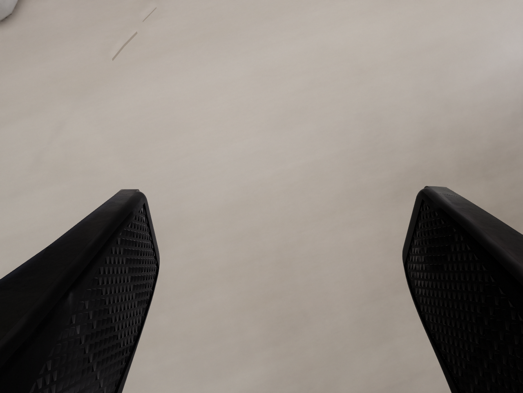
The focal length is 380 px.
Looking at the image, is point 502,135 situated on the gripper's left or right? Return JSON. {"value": "right"}
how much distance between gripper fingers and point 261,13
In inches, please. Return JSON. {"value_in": 7.4}
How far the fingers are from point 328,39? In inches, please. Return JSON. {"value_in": 7.1}
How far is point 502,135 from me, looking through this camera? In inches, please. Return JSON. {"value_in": 8.9}
